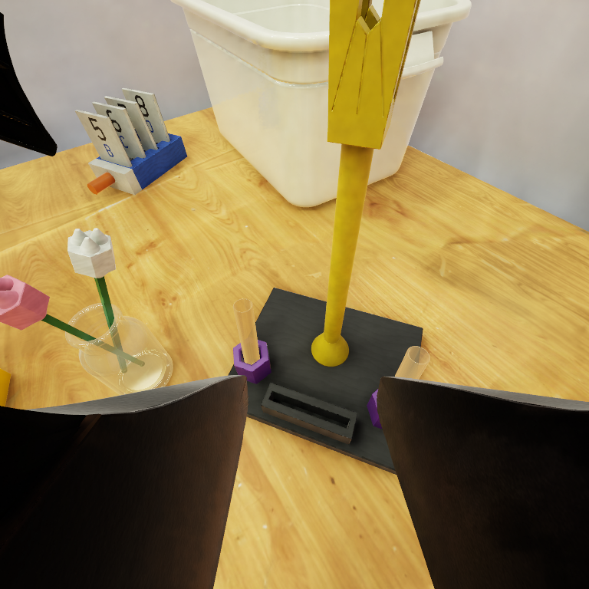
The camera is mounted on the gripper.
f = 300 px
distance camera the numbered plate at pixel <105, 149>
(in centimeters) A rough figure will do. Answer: 41 centimeters
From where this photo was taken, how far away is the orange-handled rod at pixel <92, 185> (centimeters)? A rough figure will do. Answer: 40 centimeters
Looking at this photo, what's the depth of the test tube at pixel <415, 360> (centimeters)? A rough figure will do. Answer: 18 centimeters
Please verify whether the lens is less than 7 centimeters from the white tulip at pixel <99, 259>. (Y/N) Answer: N
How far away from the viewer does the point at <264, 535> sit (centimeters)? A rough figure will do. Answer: 19 centimeters
